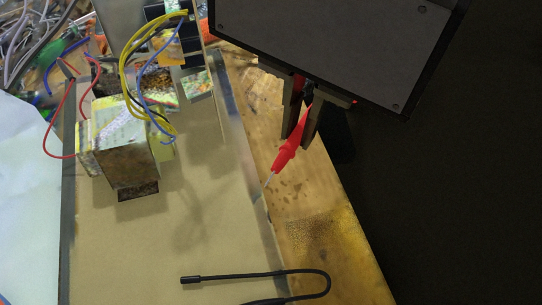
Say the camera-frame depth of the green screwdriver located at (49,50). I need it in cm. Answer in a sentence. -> It's roughly 57.3 cm from the lens.
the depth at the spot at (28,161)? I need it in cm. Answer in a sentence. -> It's 48.0 cm away.
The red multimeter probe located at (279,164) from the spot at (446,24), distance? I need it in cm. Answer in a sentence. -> The distance is about 17.5 cm.
